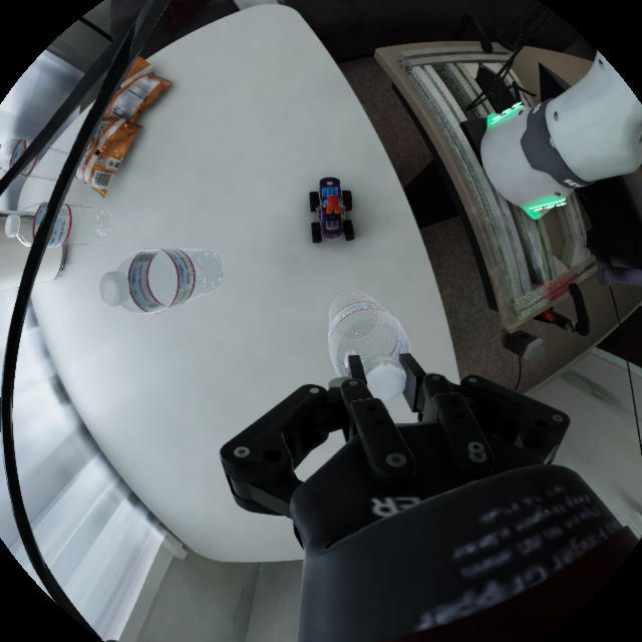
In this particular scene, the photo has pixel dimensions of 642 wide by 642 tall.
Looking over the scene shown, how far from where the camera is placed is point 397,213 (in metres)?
0.33

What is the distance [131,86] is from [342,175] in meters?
0.42

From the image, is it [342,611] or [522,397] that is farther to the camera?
[522,397]

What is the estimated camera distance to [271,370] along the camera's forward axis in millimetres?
382

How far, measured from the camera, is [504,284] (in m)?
0.38

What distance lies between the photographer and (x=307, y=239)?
0.34 metres

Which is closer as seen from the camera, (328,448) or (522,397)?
(522,397)

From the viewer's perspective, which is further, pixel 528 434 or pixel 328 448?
pixel 328 448

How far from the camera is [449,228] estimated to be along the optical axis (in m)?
1.03

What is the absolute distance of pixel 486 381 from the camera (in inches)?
4.31

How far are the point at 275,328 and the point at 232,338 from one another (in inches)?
2.64

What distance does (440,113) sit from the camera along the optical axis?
0.984 feet

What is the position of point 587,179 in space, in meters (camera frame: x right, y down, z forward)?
(0.309, -0.164, 0.165)

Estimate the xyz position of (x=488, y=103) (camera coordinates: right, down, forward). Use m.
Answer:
(0.281, -0.365, 0.279)

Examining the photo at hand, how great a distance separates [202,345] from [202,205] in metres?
0.21

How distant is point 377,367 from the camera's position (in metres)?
0.14

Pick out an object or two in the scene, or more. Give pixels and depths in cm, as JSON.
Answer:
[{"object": "purple toy car", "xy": [335, 228], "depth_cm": 29.5}, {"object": "water bottle", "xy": [347, 334], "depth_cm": 17.9}]

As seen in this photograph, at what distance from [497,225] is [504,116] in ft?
0.57
